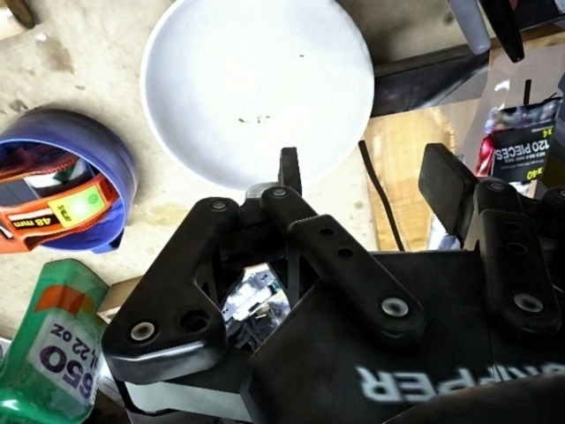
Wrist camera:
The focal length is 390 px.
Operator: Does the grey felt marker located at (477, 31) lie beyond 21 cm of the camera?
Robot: No
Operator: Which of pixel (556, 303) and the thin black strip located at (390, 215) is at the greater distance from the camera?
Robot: The thin black strip located at (390, 215)
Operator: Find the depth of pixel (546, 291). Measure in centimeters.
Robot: 7.6 cm
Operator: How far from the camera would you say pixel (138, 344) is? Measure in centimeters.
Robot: 7.3 cm
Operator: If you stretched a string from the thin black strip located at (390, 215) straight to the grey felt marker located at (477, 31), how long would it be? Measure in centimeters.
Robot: 19.7 cm
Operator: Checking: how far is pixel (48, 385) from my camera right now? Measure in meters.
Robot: 0.327 m
